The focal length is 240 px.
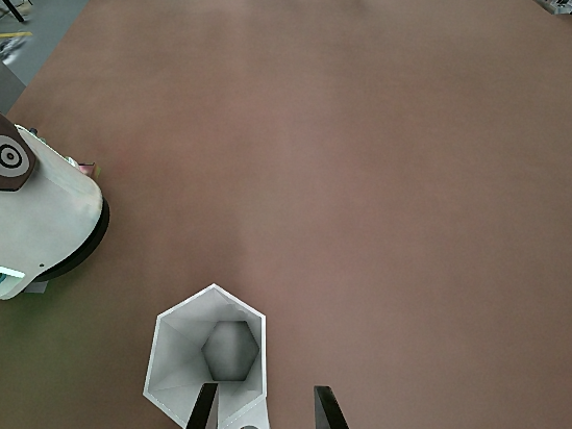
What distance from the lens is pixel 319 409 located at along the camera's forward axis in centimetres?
10.7

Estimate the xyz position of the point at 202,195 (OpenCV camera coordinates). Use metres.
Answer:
(-0.124, -0.029, 0.332)

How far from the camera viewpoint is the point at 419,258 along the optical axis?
1.023 ft

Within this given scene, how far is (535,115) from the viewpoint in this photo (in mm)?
445

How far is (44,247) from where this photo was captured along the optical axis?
224 mm

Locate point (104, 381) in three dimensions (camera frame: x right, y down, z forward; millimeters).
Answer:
(-183, 165, 226)

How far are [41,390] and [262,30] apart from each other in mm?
716

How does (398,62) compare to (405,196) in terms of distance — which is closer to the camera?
(405,196)

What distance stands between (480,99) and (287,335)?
20.25 inches

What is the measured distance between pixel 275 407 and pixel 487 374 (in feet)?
0.675

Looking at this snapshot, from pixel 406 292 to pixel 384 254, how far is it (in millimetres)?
46

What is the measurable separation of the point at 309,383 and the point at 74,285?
0.937 feet

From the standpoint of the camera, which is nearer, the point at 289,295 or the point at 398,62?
the point at 289,295

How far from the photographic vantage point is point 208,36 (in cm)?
52.9

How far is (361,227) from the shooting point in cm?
32.6

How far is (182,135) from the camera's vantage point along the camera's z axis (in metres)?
0.382

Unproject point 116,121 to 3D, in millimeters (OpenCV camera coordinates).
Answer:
(-306, -167, 390)

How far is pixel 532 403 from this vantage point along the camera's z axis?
254 millimetres

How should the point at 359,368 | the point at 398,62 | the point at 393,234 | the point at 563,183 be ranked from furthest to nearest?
the point at 398,62
the point at 563,183
the point at 393,234
the point at 359,368

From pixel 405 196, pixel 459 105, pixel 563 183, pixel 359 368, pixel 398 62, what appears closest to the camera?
pixel 359 368

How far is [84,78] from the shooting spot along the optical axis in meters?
0.441

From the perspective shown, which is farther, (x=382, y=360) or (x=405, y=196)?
(x=405, y=196)

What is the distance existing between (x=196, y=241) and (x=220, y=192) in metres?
0.079
